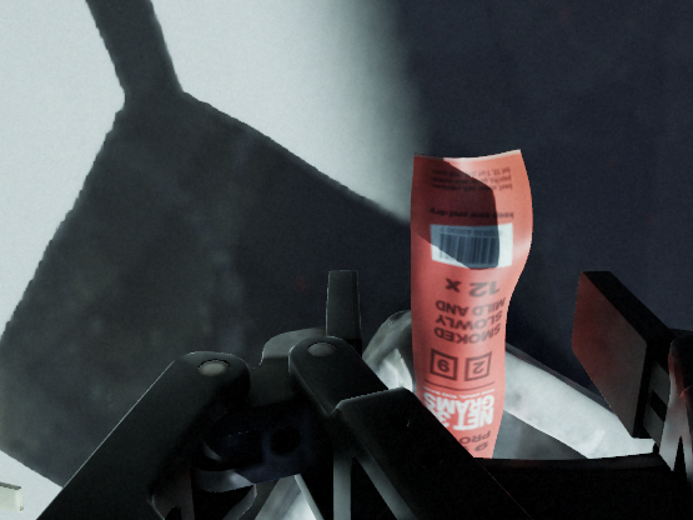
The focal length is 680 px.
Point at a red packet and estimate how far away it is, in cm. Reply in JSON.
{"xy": [465, 206], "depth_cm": 17.7}
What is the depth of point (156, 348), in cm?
30.6
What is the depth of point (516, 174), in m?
0.18
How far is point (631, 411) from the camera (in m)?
0.13
